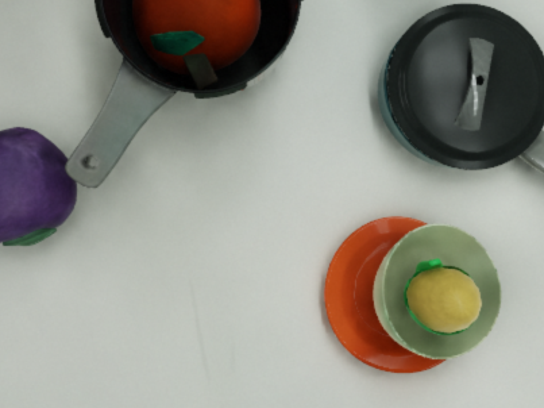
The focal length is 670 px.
Q1. The red toy tomato seen at column 196, row 29 to the spot at column 8, row 104, how far? Reply in plain English.
A1. Straight-line distance, the red toy tomato seen at column 196, row 29 to the spot at column 8, row 104: 0.150 m.

Q2. Say how far the purple plush toy seen at column 7, row 206 is from the cookware seen at column 471, row 91. Use a full sentence.
A2. The distance separating the purple plush toy seen at column 7, row 206 and the cookware seen at column 471, row 91 is roughly 0.288 m.

Q3. what is distance of the purple plush toy seen at column 7, row 206 to the camera
Use a full sentence.
A3. The camera is separated from the purple plush toy seen at column 7, row 206 by 0.391 m.

Q4. Depth-wise, which is further back, the spot at column 8, row 104 or the spot at column 72, row 168? Use a full sentence.
A4. Ranking the spot at column 8, row 104 and the spot at column 72, row 168 by depth, the farther comes out as the spot at column 8, row 104.

Q5. If I'm looking through this camera, how far away is the cookware seen at column 471, row 91? Use a full sentence.
A5. The cookware seen at column 471, row 91 lies at roughly 0.417 m from the camera.

Q6. From this vantage point, how far off is the red toy tomato seen at column 196, row 29? Use a full sentence.
A6. Measured from the camera, the red toy tomato seen at column 196, row 29 is 0.384 m away.

